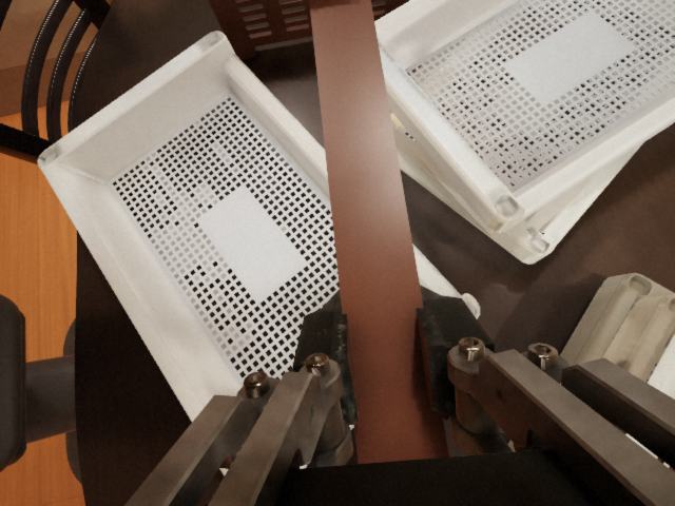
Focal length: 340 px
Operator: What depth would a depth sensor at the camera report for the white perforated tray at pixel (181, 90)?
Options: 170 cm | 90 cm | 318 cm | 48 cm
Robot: 48 cm
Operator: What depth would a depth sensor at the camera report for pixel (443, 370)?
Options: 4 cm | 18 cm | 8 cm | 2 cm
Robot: 8 cm
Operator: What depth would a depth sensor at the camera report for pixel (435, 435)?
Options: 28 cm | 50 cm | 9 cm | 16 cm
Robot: 9 cm
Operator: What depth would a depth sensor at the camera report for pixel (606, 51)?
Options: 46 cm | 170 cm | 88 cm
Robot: 46 cm
